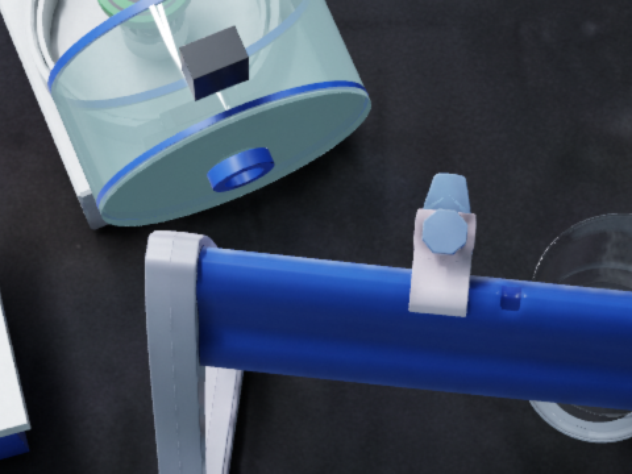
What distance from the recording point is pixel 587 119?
106.2 cm

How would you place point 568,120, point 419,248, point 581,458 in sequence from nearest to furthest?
1. point 419,248
2. point 581,458
3. point 568,120

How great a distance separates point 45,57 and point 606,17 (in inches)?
13.04

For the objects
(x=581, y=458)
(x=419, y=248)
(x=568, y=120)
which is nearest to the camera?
(x=419, y=248)

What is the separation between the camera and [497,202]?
1.04 m

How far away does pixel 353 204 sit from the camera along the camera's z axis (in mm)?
1047

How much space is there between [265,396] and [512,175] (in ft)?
0.63

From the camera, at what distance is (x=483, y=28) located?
1.08m

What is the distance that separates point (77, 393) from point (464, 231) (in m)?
0.35

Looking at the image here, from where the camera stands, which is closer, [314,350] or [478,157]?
[314,350]

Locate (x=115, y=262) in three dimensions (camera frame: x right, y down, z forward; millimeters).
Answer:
(-114, 15, 1038)

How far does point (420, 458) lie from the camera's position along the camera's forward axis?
1.00m

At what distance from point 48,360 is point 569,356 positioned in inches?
14.16

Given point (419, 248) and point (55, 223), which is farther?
point (55, 223)

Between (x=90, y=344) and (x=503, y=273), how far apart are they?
0.769ft

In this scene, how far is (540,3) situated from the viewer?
3.569 feet

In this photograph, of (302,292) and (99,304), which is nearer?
(302,292)

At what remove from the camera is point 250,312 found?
766mm

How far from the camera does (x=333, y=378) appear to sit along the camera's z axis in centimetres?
79.8

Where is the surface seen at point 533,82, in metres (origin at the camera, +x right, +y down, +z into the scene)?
(0.127, -0.090, 1.071)

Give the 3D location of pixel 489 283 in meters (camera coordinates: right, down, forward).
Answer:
(0.070, 0.019, 0.748)

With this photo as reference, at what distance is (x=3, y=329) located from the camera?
923mm
